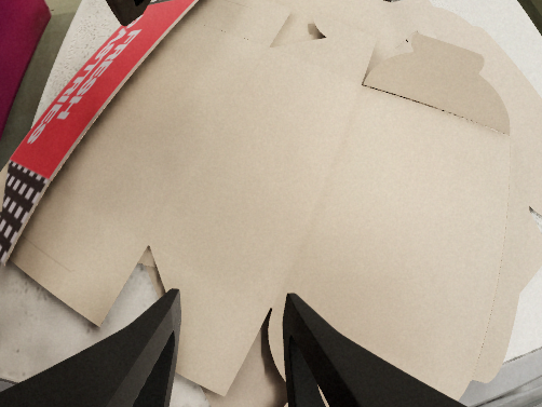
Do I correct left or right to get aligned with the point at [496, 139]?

right

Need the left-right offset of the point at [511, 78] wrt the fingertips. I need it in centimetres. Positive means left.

-30.6

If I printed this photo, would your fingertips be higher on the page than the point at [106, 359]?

yes

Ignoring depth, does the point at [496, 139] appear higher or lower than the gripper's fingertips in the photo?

higher

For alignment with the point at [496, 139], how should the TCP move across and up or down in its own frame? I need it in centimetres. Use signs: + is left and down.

(-19.9, -3.7)

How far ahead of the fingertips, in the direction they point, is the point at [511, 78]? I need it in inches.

8.3

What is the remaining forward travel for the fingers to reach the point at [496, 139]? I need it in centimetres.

11.4

